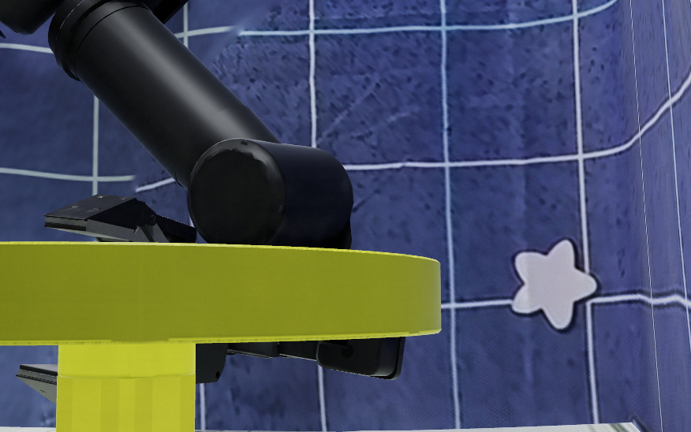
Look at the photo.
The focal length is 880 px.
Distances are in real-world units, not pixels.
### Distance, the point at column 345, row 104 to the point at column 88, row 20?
About 0.204 metres

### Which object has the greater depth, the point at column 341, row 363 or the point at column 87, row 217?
The point at column 341, row 363

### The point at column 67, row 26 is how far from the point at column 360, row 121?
About 0.231 metres

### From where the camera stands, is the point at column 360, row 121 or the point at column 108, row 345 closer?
The point at column 108, row 345

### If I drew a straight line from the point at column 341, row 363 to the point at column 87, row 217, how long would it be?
About 0.170 metres

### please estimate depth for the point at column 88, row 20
About 0.646 metres

